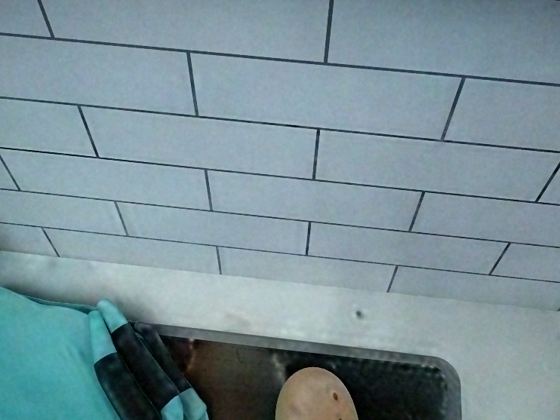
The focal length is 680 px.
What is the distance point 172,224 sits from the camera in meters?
0.356

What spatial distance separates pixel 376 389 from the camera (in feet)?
1.193

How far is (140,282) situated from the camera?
0.399 meters

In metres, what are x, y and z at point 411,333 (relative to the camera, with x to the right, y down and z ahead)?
(0.075, 0.070, 0.384)

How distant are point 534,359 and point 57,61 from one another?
0.959ft

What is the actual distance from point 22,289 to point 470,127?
0.894 ft

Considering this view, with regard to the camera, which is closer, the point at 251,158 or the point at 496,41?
the point at 496,41

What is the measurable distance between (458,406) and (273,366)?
10.0cm

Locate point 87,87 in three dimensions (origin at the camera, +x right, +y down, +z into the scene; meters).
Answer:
(-0.076, -0.049, 0.267)

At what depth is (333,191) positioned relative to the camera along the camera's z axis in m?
0.311

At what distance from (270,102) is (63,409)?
191 mm

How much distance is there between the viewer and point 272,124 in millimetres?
273

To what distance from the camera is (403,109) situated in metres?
0.257

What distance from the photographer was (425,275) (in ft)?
1.225

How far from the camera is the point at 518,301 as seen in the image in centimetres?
38.8

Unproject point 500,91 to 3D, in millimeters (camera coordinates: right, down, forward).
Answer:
(79, -43, 243)

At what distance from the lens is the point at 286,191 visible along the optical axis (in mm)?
315

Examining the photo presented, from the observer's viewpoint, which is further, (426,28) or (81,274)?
(81,274)

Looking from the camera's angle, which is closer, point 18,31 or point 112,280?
point 18,31

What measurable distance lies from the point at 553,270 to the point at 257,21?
216mm

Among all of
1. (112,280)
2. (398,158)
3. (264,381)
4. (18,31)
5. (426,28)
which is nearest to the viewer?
(426,28)

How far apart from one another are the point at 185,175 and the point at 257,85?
0.075 meters

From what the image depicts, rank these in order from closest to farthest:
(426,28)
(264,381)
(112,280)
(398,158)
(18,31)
(426,28) < (18,31) < (398,158) < (264,381) < (112,280)
